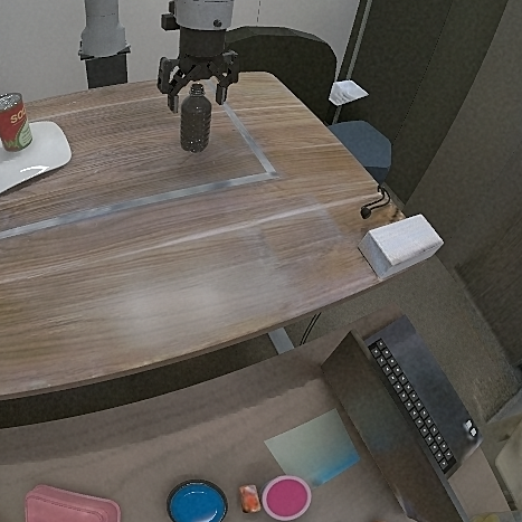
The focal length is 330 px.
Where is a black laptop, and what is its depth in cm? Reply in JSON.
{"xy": [407, 401], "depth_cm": 47.7}
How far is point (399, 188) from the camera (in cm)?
193.8
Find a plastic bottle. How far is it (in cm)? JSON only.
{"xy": [198, 103], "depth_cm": 56.7}
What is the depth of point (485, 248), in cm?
137.1
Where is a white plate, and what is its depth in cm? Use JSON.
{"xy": [6, 170], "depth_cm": 53.1}
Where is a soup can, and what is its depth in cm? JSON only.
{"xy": [2, 110], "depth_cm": 48.4}
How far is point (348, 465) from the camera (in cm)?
41.8
